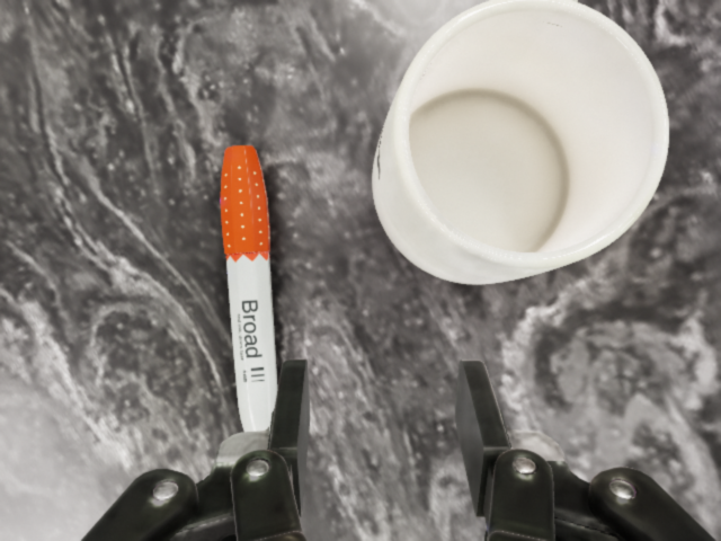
Please determine how far apart the marker near (245, 311) and the white mug near (464, 149) are. (Unit: centimeters) Answer: 13.2 centimeters
Please determine how far apart the point at (447, 532) and the point at (179, 319) are. (Unit: centimeters) Answer: 16.9 centimeters
Please determine how far apart the point at (69, 348) and the point at (107, 212) are. (Unit: centimeters) Answer: 7.0 centimeters
Please determine how far apart the point at (327, 140) and the point at (302, 171) are. (Unit: centimeters) Answer: 2.0 centimeters
How far does the camera sit from the marker near (245, 311)? (Unit: centimeters) Answer: 27.8 centimeters
